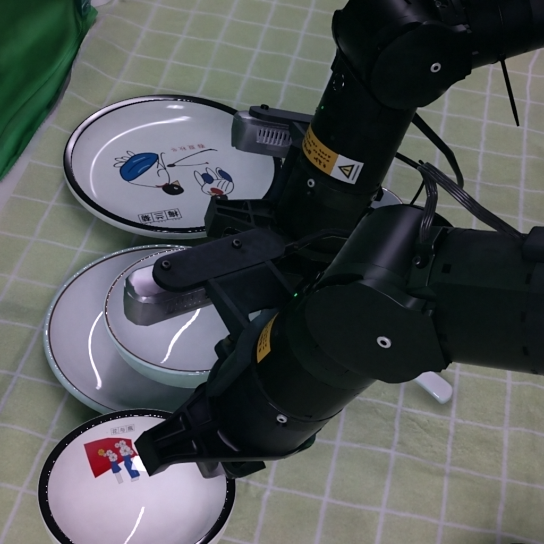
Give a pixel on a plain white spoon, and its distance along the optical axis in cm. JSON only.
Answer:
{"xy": [432, 385], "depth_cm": 85.7}

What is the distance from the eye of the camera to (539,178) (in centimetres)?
106.7

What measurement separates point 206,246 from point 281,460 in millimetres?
240

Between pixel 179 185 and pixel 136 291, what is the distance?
1.371 ft

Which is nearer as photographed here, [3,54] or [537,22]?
[537,22]

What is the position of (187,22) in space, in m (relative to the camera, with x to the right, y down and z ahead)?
(-0.087, -0.257, 1.206)

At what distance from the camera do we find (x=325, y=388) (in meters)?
0.546

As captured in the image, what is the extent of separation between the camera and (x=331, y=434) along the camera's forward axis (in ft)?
2.721

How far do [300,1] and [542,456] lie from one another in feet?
2.020

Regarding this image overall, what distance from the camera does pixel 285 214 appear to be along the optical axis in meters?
0.758

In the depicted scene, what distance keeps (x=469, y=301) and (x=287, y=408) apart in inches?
5.42

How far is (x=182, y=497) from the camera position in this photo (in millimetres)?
712

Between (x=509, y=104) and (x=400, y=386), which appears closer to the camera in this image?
(x=400, y=386)

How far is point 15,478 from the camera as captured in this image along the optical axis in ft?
2.557

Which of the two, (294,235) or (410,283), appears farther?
(294,235)

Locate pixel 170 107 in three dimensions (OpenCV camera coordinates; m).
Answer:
(-0.092, -0.150, 1.071)

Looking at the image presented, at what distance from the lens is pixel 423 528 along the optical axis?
77.9 centimetres

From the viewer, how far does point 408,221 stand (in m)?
0.506
